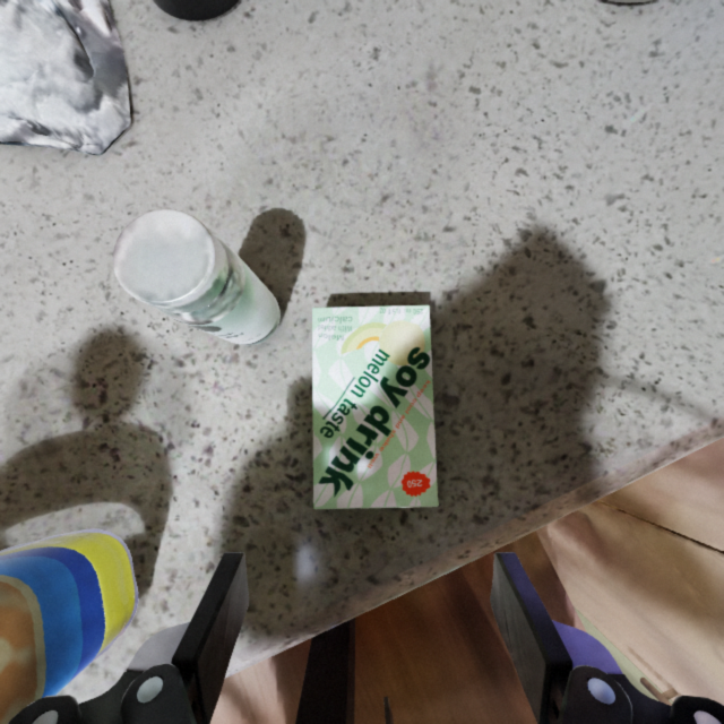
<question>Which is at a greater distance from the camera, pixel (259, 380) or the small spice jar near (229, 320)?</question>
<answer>pixel (259, 380)</answer>
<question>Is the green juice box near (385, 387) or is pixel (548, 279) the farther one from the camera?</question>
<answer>pixel (548, 279)</answer>
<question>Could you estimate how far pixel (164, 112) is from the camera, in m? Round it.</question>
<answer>0.25m</answer>
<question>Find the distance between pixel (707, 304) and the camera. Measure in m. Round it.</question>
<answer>0.24m</answer>
